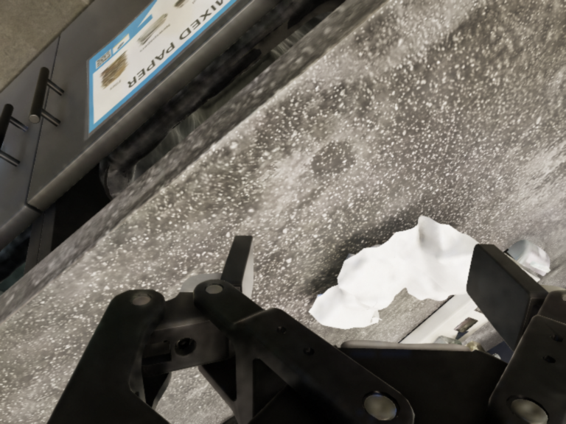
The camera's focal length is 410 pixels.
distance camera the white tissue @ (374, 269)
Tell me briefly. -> Somewhere near 341mm.
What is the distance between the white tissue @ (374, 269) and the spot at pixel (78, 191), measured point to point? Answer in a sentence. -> It comes to 370mm.
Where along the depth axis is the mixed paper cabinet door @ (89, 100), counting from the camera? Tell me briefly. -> About 491mm.
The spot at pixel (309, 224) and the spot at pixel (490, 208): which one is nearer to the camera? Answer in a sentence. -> It's the spot at pixel (309, 224).
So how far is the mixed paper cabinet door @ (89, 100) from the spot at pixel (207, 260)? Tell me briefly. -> Just about 298mm.
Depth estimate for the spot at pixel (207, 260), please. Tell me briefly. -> Looks like 324mm.
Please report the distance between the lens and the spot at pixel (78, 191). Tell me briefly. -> Roughly 497mm from the viewpoint.
